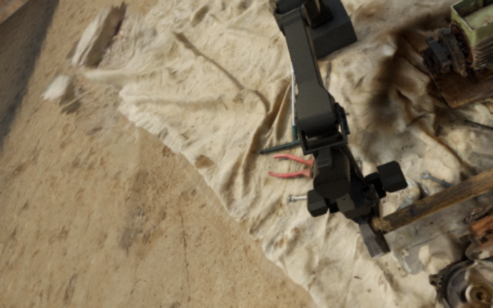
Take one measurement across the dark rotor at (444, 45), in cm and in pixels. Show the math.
Actual size ≈ 9.7 cm
Opposite edges: (443, 73), (446, 28)
Size in pixels = √((446 − 443)² + (73 − 28)²) = 45 px
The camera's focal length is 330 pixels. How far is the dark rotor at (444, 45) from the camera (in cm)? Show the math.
Depth = focal length × actual size ÷ size in pixels = 330 × 9.7 ÷ 45 = 71.1 cm
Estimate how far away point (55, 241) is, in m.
1.289
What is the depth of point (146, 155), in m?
1.239
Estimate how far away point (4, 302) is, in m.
1.277
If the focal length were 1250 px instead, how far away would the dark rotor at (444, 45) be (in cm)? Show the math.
Depth = focal length × actual size ÷ size in pixels = 1250 × 9.7 ÷ 45 = 269.4 cm
